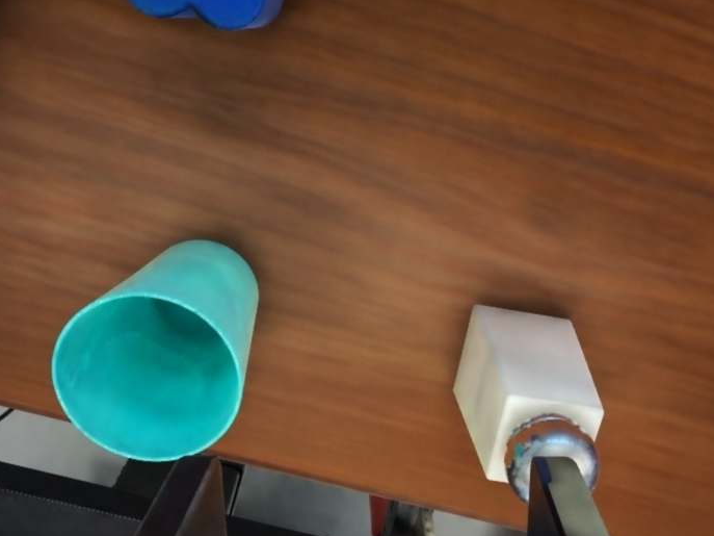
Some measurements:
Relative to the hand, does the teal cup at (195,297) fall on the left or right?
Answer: Left.
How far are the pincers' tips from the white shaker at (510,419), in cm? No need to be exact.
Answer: Approximately 9 cm.
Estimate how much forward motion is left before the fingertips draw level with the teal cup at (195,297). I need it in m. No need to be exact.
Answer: Approximately 0.07 m.
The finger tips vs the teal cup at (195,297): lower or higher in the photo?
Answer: Lower.
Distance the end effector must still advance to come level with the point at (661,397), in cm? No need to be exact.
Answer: Approximately 14 cm.
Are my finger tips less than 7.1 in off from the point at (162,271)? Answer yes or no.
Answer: Yes.
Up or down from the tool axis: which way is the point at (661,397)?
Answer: Down.
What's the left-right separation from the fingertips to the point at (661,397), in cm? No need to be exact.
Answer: Right: 10 cm.
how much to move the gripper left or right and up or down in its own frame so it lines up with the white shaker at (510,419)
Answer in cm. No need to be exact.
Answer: Right: 4 cm and down: 2 cm.
